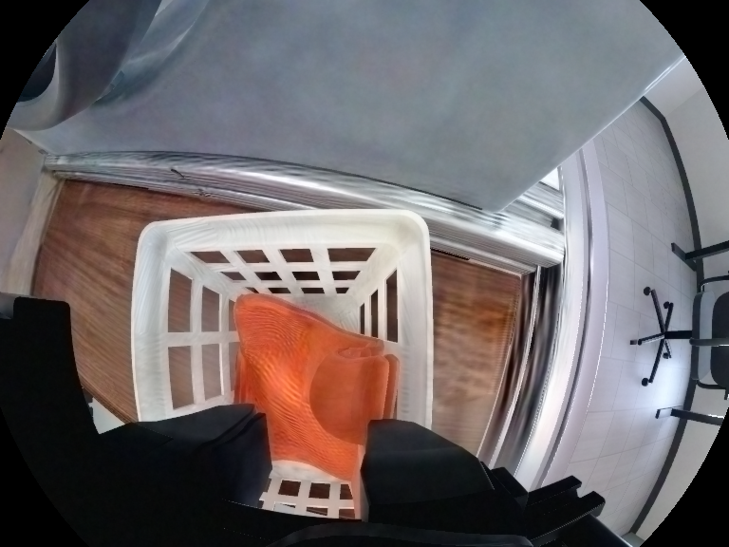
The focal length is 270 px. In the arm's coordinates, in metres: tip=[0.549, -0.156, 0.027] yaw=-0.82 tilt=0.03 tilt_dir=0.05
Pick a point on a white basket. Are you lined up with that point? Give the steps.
White basket: pixel (409, 247)
Going straight down, the gripper lands at: (331, 394)
Error right in the image ~ 0.028 m
Error up in the image ~ 0.056 m
Image right, in the arm's axes = (cos(yaw), sin(yaw)) = (cos(-0.82), sin(-0.82)) = (0.682, -0.731)
Image up, in the arm's axes = (-sin(yaw), cos(yaw)) = (0.731, 0.682)
Move = error right * image right + error up * image up = 0.028 * (0.682, -0.731) + 0.056 * (0.731, 0.682) = (0.060, 0.018) m
New position = tip + move = (0.549, -0.156) + (0.060, 0.018) = (0.609, -0.138) m
Length of the move = sqrt(0.060**2 + 0.018**2) = 0.063 m
Lined up (within 0.02 m)? 0.063 >= 0.02, so no
